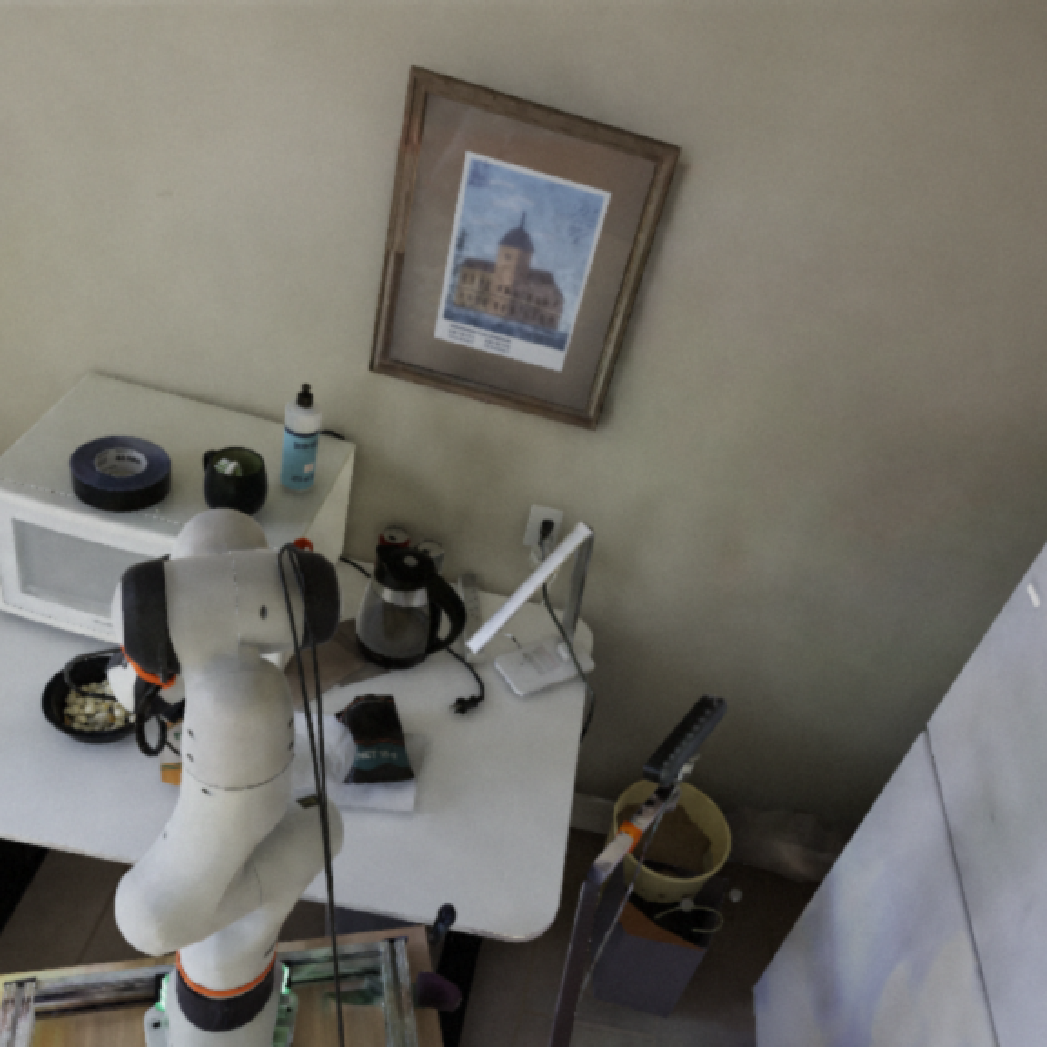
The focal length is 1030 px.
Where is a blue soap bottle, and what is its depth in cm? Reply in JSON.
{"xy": [306, 420], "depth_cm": 180.4}
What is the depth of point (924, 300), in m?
1.83
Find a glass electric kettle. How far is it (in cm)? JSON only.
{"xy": [409, 589], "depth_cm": 193.5}
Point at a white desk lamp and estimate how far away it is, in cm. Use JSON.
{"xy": [551, 564], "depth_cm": 193.2}
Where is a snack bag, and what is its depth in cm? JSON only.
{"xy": [366, 715], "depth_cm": 184.6}
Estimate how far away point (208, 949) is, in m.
1.19
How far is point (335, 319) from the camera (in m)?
1.92
